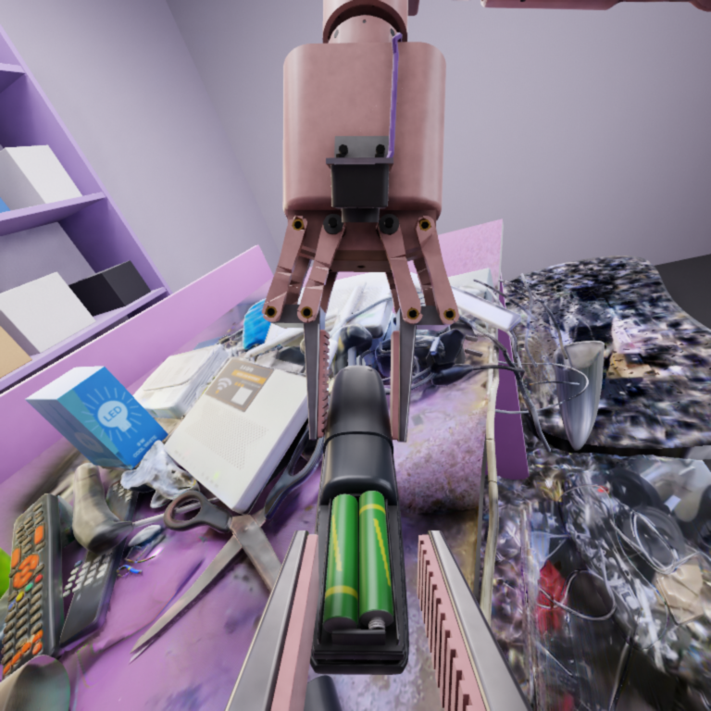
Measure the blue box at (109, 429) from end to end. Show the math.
True size: about 13.8 cm
Opposite edges: (59, 376), (140, 461)
Apparent size = sqrt((140 - 59)^2 + (461 - 376)^2) = 117 px
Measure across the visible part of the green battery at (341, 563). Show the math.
True size: about 1.0 cm
Opposite edges: (327, 563), (358, 563)
Apparent size = 358 - 327 = 31 px
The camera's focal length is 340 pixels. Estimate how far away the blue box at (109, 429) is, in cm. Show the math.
Depth = focal length * true size / apparent size = 340 * 13.8 / 117 = 40.1 cm
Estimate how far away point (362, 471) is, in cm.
14.6
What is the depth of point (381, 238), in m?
0.174
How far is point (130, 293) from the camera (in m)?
1.420
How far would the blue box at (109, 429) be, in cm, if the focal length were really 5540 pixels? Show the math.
Depth = focal length * true size / apparent size = 5540 * 13.8 / 117 = 653.4 cm
